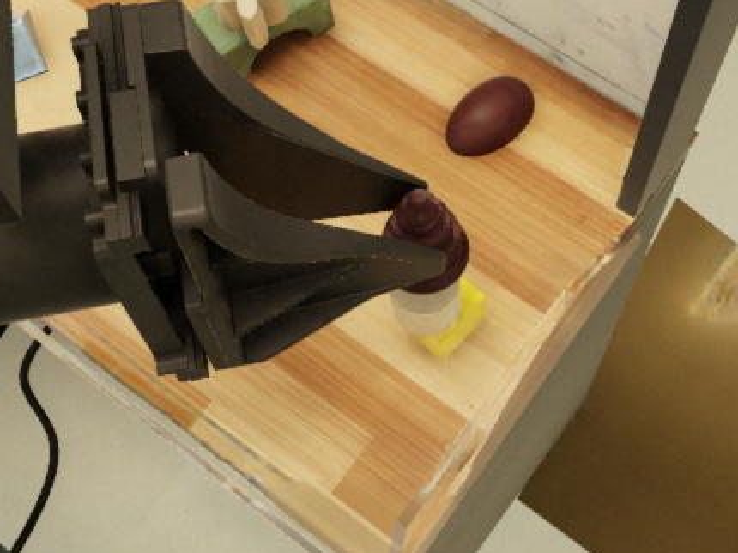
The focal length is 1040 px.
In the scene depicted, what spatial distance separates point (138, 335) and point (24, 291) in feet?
0.58

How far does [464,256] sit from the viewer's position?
0.38 m

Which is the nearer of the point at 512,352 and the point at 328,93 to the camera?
the point at 512,352

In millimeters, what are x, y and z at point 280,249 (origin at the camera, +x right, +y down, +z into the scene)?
(-26, -8, 307)

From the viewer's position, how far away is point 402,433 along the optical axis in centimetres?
45.5

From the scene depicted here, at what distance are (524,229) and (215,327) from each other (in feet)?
0.66

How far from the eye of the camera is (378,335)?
18.57 inches

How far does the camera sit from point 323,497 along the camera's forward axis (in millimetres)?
449

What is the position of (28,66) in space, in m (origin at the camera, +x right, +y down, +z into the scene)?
(-0.172, -0.106, 0.535)

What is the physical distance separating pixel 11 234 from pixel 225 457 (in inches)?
7.37

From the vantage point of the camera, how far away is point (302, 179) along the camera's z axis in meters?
0.36

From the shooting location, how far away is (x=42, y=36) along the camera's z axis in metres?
0.55

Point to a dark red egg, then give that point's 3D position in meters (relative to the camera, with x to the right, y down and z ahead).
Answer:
[489,122], at (0.057, -0.071, 0.489)

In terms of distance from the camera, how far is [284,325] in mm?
360

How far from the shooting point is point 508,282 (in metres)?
0.47

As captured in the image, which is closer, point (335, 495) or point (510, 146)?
point (335, 495)

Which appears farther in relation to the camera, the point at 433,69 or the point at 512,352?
the point at 433,69

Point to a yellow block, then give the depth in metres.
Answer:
[441,344], 0.442 metres

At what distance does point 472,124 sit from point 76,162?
9.09 inches
